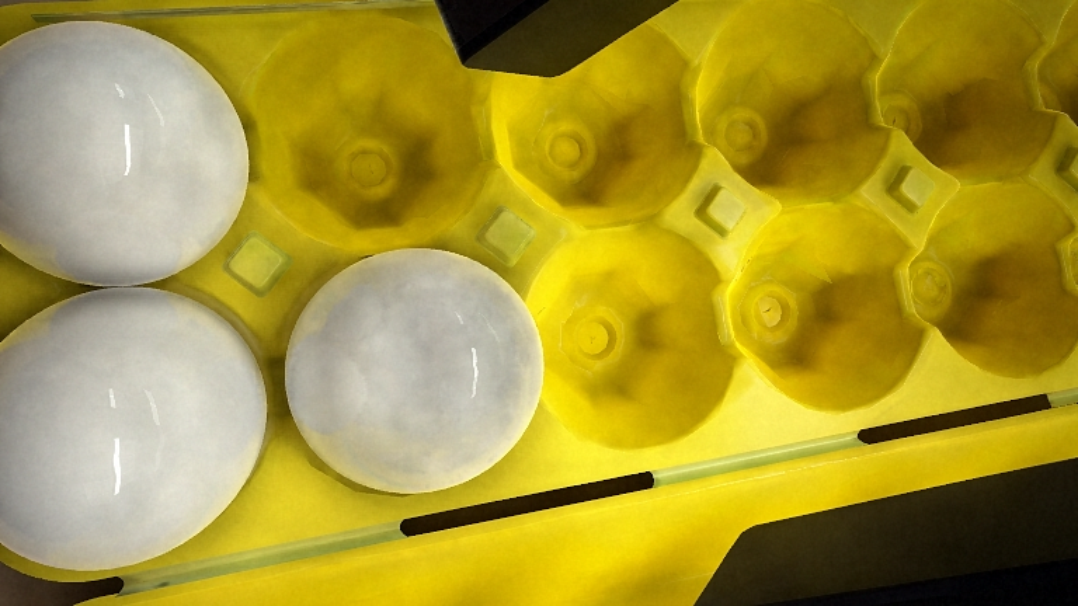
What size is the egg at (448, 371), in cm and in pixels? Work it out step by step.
Actual span ≈ 4.5 cm
Endpoints: (285, 371), (543, 371)
Span in pixels = 543 - 285 = 258 px
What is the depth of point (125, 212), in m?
0.11
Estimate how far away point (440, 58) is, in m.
0.16
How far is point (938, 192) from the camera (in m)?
0.18
